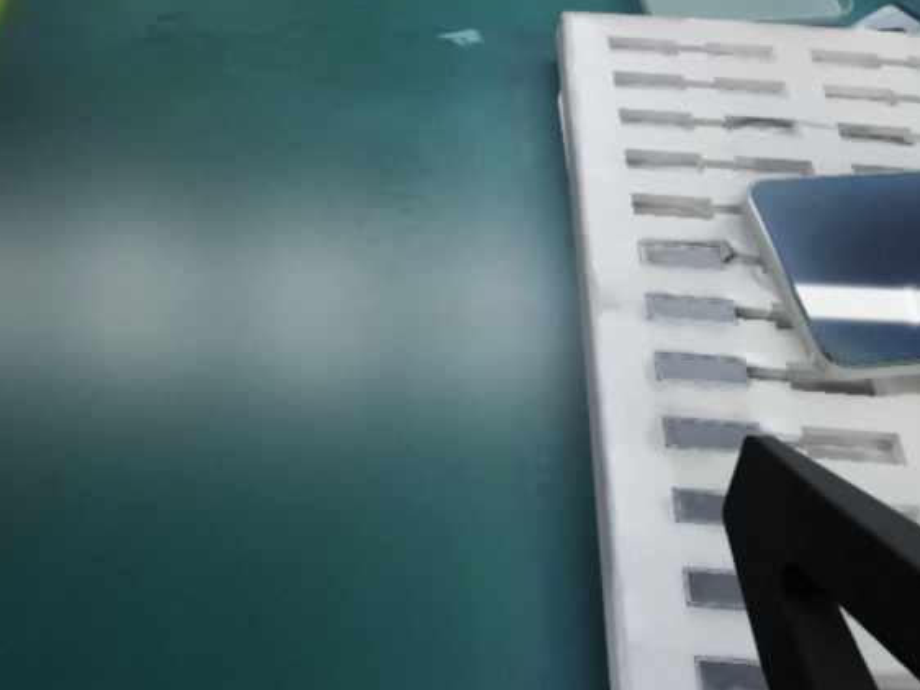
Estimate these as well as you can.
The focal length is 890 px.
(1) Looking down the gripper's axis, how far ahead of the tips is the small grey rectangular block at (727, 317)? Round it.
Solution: 5 inches
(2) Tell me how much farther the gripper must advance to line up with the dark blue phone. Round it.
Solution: 6 inches
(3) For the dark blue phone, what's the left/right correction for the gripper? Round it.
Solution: right: 6 inches
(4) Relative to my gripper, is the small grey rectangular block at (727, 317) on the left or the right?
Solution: right
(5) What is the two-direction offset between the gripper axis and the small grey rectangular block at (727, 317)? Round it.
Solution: right: 4 inches / down: 3 inches
